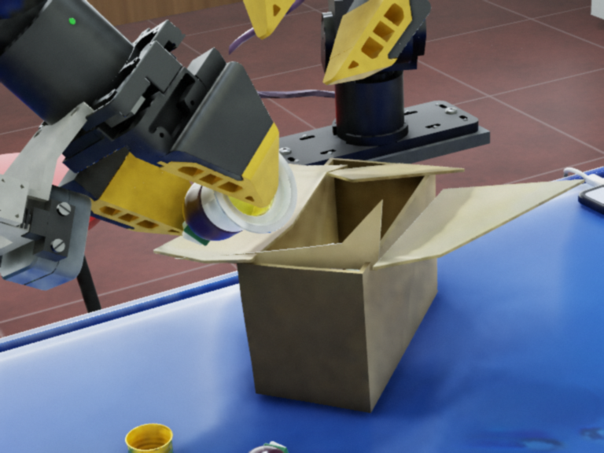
The brown cardboard box @ 402,234 sits 89.9cm from the camera.
The white phone cable @ 594,179 sits 116.3cm from the camera.
The spot at pixel 390,416 sits 86.8cm from the camera.
The spot at pixel 377,114 sits 119.5cm from the camera.
The spot at pixel 524,356 sits 92.5cm from the camera.
